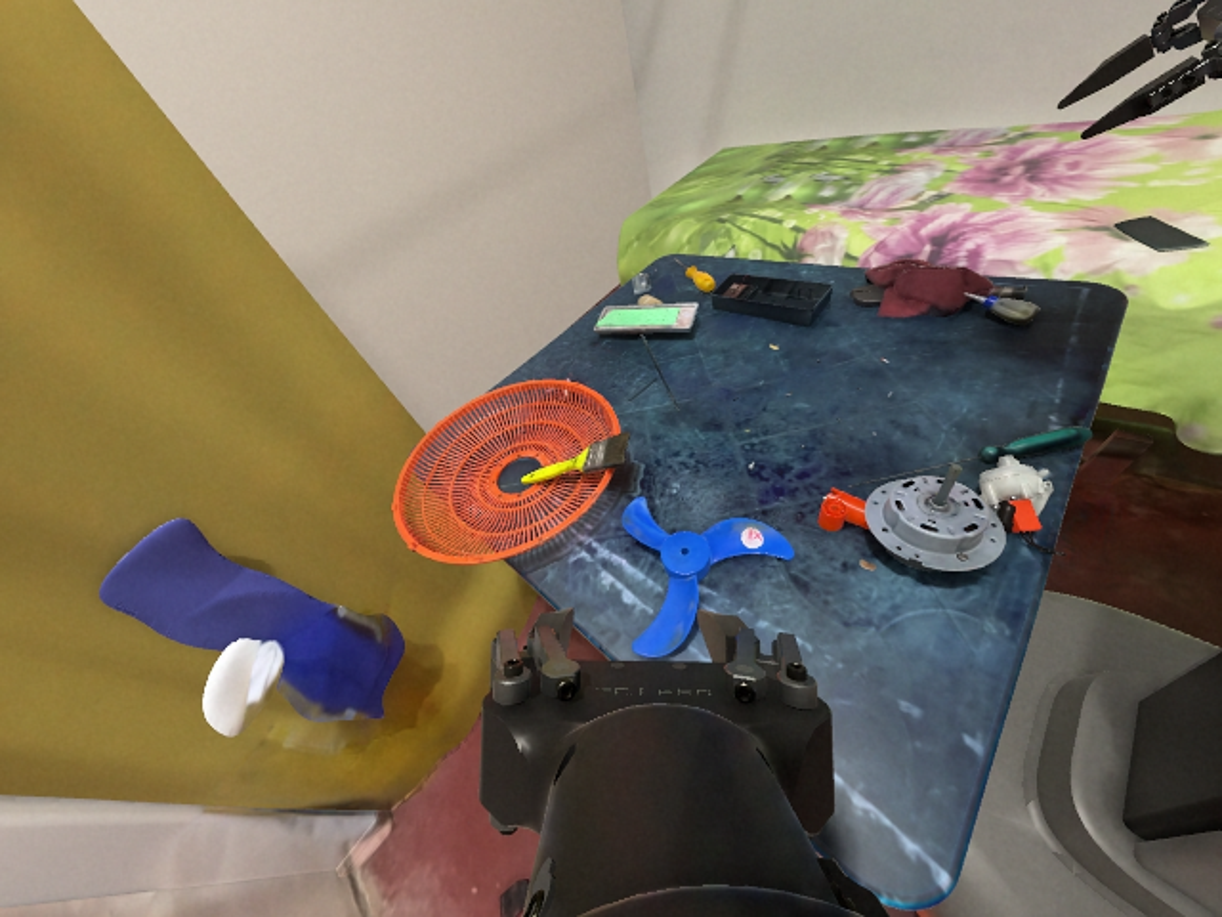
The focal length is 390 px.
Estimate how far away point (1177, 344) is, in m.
0.757
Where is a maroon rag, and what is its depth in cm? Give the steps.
Position in the image: (919, 281)
Edge pixels: (929, 262), (929, 315)
Size in pixels = 315 - 262 = 53 px
Actual size ≈ 7.4 cm
Depth = focal length × actual size / size in pixels = 390 × 7.4 / 53 = 54.5 cm
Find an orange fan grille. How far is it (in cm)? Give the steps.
Position in the image: (400, 520)
Edge pixels: (395, 523), (618, 421)
Size in pixels = √((618 - 395)² + (523 - 421)²) = 245 px
Actual size ≈ 31.9 cm
Depth = focal length × actual size / size in pixels = 390 × 31.9 / 245 = 50.8 cm
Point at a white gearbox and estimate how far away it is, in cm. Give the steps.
Position in the image: (1016, 511)
Edge pixels: (1009, 456), (1026, 542)
Size in pixels = √((1026 - 1009)² + (542 - 456)²) = 88 px
Actual size ≈ 7.8 cm
Depth = focal length × actual size / size in pixels = 390 × 7.8 / 88 = 34.6 cm
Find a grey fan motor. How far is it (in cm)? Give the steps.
Position in the image: (946, 526)
Edge pixels: (902, 479), (919, 569)
Size in pixels = √((919 - 902)² + (569 - 479)²) = 92 px
Actual size ≈ 7.9 cm
Depth = focal length × actual size / size in pixels = 390 × 7.9 / 92 = 33.5 cm
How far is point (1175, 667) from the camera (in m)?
0.537
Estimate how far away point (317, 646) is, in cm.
61.3
